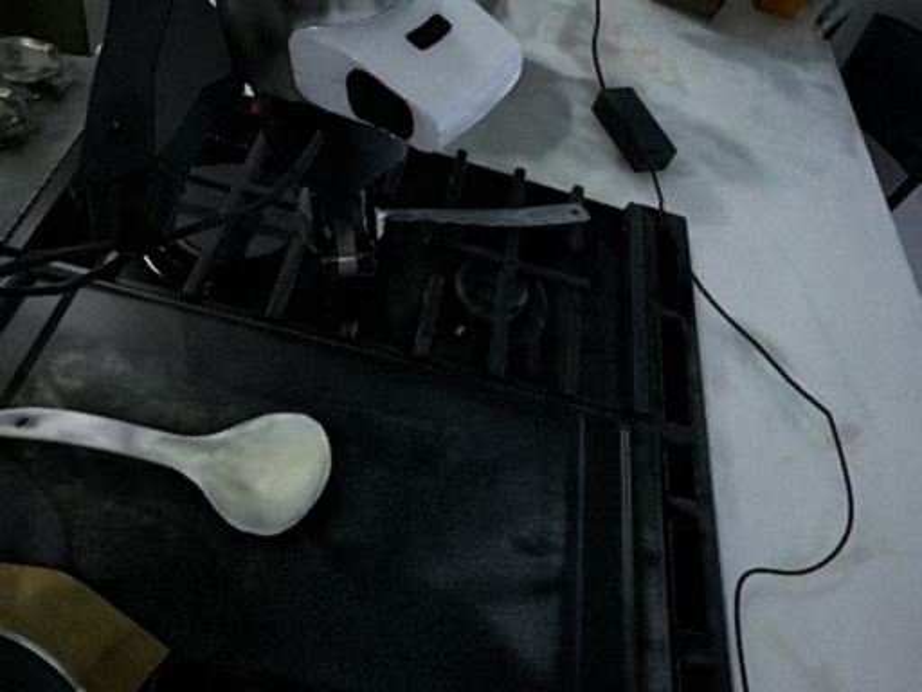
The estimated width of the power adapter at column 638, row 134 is five centimetres.
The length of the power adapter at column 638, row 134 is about twelve centimetres.
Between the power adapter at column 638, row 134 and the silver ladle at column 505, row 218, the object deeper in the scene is the power adapter.
